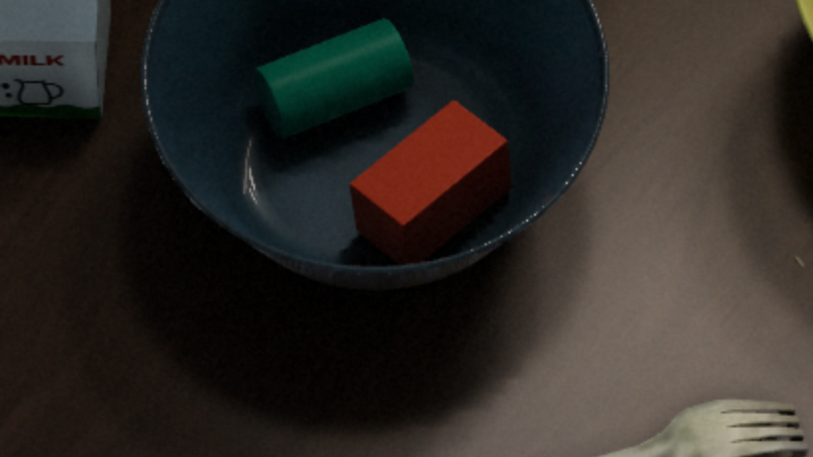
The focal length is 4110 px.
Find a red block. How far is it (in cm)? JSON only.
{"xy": [450, 179], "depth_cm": 155.9}
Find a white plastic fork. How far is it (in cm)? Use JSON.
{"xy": [705, 422], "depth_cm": 154.4}
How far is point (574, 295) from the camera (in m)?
1.582
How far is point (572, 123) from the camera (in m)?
1.570
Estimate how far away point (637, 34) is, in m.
1.641
